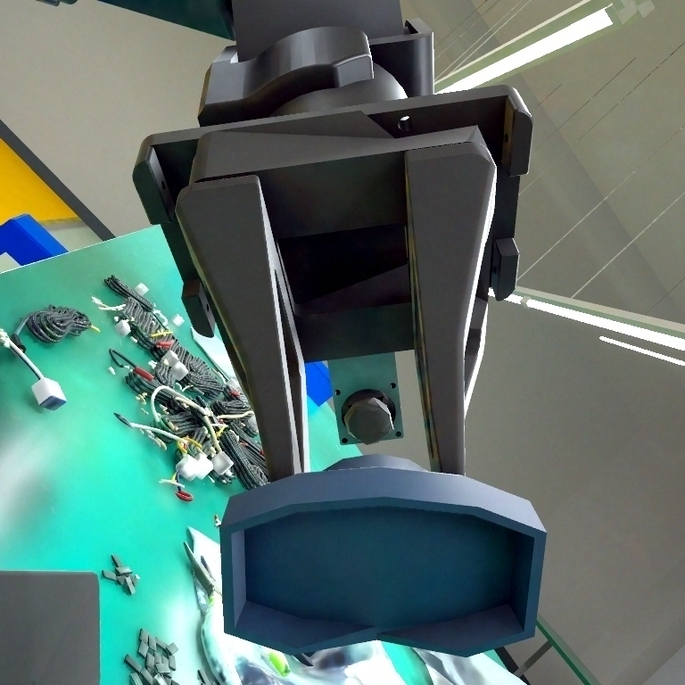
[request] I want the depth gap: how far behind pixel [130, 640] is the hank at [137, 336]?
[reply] about 0.550m
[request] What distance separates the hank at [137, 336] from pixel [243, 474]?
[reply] about 0.301m
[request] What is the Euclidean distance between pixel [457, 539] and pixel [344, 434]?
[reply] about 0.143m
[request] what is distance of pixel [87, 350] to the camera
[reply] about 0.703m
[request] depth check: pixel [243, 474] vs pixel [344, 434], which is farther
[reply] pixel [243, 474]
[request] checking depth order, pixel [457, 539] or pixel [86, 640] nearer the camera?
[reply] pixel [86, 640]
